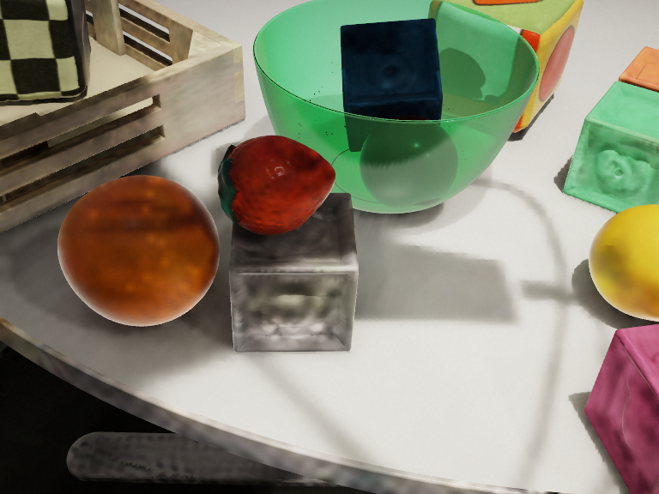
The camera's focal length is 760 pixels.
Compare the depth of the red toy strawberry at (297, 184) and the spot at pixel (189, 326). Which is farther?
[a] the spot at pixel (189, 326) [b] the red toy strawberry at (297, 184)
a
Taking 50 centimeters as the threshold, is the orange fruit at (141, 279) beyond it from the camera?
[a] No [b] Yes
a
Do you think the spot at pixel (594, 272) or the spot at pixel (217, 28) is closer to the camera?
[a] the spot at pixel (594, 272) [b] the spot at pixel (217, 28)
a
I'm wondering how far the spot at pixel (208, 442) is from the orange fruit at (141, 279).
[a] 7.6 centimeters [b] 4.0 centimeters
a
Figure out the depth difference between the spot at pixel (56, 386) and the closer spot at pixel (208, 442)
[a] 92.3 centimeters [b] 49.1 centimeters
a
